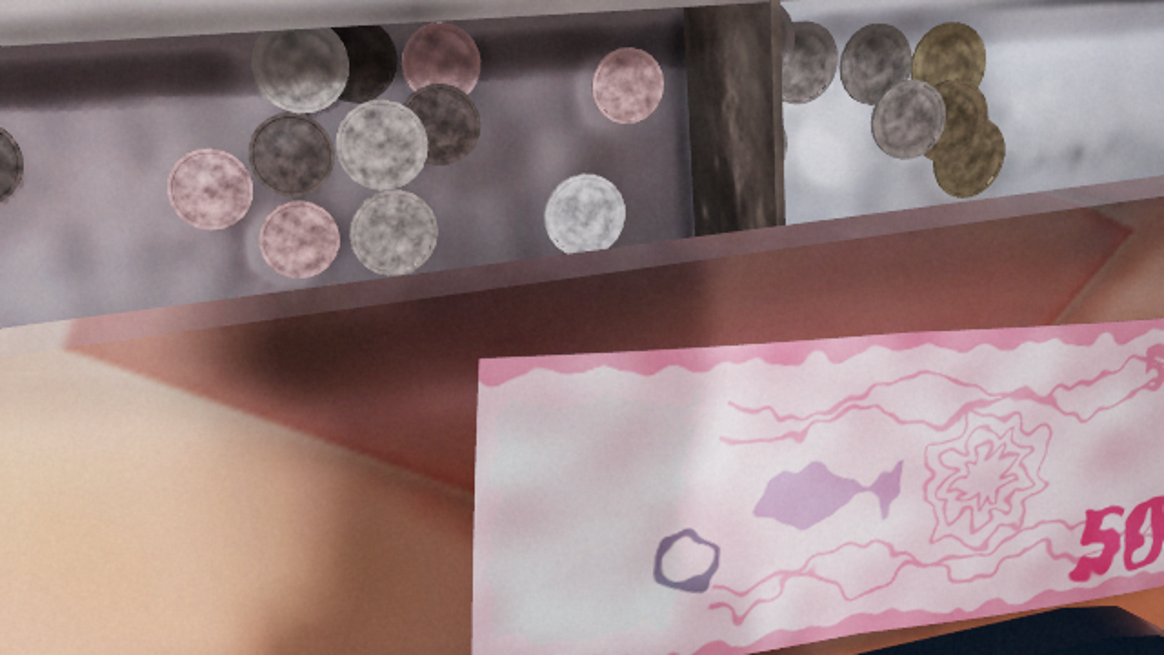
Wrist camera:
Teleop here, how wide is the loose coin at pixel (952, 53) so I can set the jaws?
1.7 centimeters
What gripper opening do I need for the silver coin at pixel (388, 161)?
2.3 centimeters
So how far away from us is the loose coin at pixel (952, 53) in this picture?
32.9 centimeters
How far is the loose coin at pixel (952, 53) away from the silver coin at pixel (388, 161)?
17.0 centimeters
